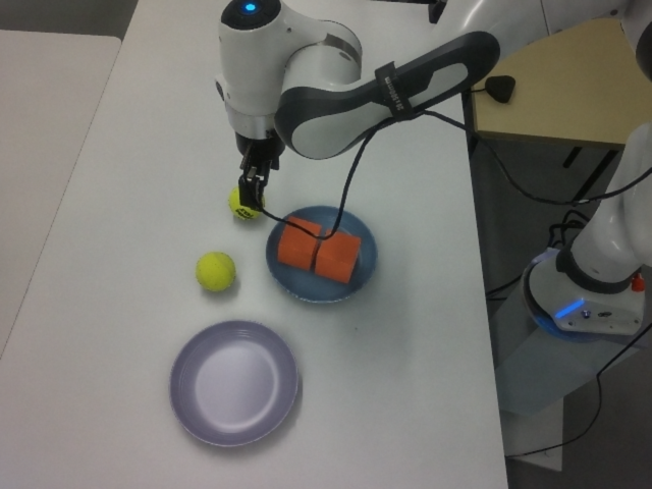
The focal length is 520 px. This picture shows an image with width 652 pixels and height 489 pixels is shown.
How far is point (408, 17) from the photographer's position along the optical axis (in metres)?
1.331

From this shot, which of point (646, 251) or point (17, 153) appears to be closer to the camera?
point (646, 251)

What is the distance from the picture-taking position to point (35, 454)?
0.764 m

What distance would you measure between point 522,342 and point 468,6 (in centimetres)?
84.4

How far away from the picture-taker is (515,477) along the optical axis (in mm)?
1485

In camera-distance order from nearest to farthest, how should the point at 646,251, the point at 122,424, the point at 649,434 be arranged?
the point at 646,251, the point at 122,424, the point at 649,434

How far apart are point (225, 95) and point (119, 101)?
559 millimetres

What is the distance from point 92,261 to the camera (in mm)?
933

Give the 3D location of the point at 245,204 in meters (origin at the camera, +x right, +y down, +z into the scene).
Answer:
(-0.126, -0.063, 0.810)

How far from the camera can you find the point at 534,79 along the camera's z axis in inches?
51.90

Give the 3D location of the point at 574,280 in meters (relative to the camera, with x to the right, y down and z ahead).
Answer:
(0.454, 0.066, 0.954)

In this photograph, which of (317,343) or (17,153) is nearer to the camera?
(317,343)

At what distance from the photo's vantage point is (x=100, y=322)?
87.4 cm

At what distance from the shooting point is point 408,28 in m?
1.310

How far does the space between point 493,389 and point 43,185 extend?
909 mm

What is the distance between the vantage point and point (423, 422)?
81.2 cm

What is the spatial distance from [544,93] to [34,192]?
1176 mm

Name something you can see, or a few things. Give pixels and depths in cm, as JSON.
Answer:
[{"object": "purple plate", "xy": [232, 392], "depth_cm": 81.6}, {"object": "small black electronics", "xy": [501, 91], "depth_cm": 126.3}, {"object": "orange cube", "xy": [339, 246], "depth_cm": 89.2}, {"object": "yellow tennis ball", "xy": [219, 275], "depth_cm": 86.4}]
